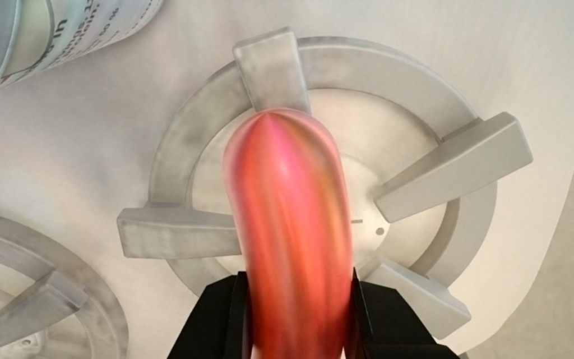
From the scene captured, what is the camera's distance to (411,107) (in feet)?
0.397

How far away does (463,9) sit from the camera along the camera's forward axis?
117mm

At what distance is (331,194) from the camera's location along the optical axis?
7.4 centimetres

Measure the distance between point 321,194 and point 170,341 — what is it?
0.157 meters

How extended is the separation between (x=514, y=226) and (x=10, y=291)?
22.2cm

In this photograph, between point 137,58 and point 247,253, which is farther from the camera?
point 137,58

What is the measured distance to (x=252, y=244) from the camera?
0.079 meters

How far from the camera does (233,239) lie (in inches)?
5.12

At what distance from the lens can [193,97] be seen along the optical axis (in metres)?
0.120

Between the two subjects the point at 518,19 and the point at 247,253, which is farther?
the point at 518,19

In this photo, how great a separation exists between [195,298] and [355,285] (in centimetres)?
10.5

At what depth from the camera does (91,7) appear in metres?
0.070

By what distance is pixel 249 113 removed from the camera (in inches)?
5.17

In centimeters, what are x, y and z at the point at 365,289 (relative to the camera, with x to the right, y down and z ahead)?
(2.0, 2.9, 9.8)

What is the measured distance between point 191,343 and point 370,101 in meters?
0.093

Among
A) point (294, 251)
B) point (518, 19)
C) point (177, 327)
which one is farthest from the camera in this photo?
point (177, 327)

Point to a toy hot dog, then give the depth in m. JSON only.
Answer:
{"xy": [287, 222], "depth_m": 0.072}

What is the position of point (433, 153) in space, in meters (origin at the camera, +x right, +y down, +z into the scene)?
(0.047, -0.008, 0.122)
